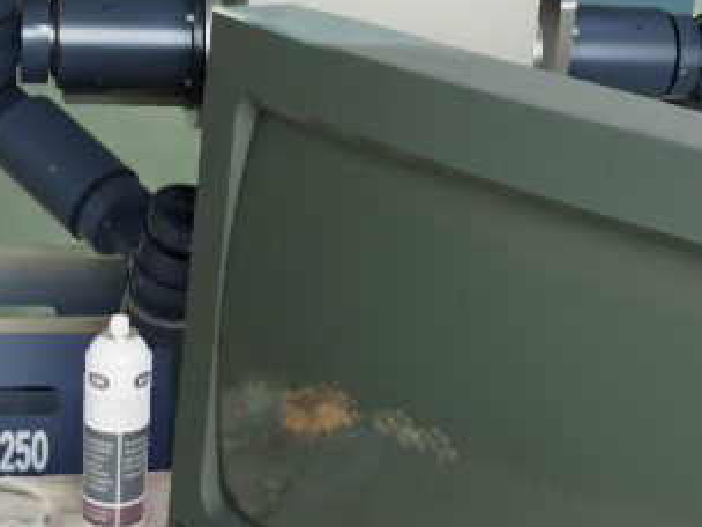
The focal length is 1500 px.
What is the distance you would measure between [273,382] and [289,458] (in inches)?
2.13

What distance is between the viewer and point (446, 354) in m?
0.915

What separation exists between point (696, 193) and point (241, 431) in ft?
1.431

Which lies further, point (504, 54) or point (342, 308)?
point (504, 54)

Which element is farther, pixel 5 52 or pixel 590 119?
pixel 5 52

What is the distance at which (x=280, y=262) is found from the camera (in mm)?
1029

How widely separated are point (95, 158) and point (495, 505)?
616 mm

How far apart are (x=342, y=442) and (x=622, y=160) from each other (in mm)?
299

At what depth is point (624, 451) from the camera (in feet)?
2.746

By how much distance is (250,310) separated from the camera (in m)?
1.062

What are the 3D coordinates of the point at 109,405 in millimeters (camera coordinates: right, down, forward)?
(-203, 119, 1267)

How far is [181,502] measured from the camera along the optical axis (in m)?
1.169

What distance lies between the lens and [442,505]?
93.4 centimetres

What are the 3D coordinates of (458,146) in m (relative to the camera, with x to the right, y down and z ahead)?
(0.063, -0.069, 0.882)

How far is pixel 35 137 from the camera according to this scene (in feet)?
4.542

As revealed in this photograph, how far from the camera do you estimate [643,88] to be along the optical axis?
1.578 m

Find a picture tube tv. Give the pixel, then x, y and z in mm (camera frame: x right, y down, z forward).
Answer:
[474,396], at (75, 80, 903)

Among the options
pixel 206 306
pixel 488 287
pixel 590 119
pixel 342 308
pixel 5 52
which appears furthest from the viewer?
pixel 5 52
